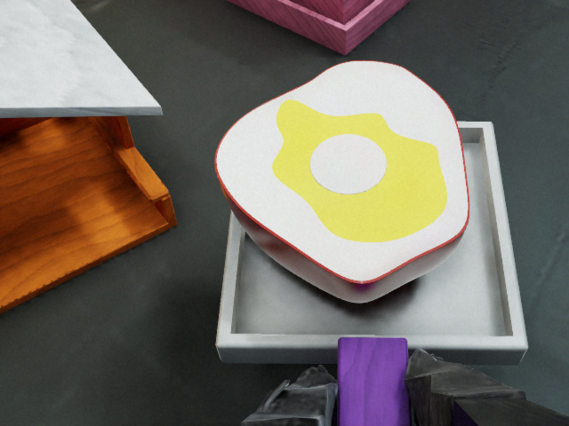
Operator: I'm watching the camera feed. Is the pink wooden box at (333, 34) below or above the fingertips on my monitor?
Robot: above
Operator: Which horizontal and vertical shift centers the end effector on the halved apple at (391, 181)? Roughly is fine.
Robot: right: 1 cm and up: 3 cm
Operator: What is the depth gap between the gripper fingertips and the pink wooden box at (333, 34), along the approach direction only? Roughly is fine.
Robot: roughly 16 cm
